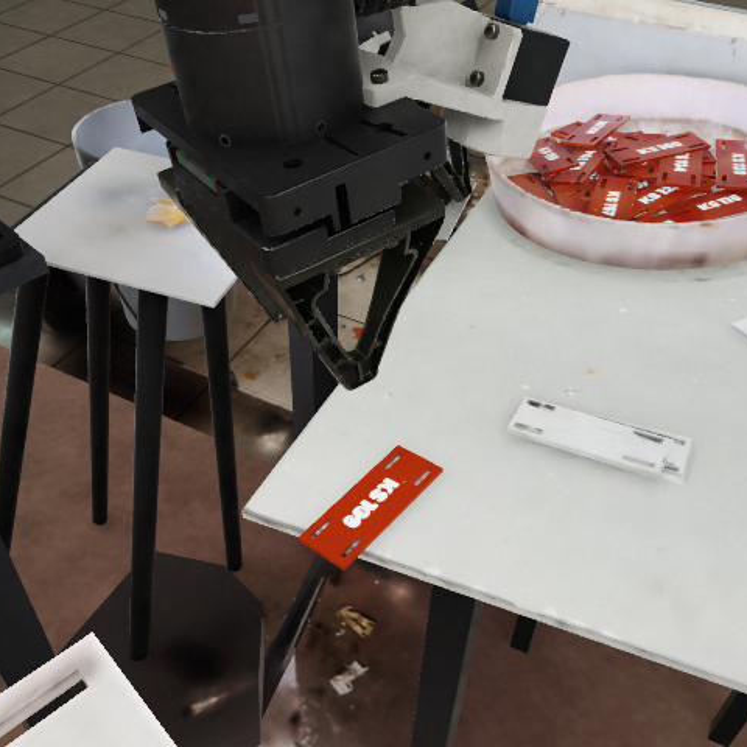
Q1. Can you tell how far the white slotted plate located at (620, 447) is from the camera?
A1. The distance between the lens and the white slotted plate located at (620, 447) is 16.0 in.

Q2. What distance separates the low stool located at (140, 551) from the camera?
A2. From the viewpoint of this photo, the low stool located at (140, 551) is 30.6 in away.

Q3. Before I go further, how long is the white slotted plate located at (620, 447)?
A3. The maximum extent of the white slotted plate located at (620, 447) is roughly 3.0 in.

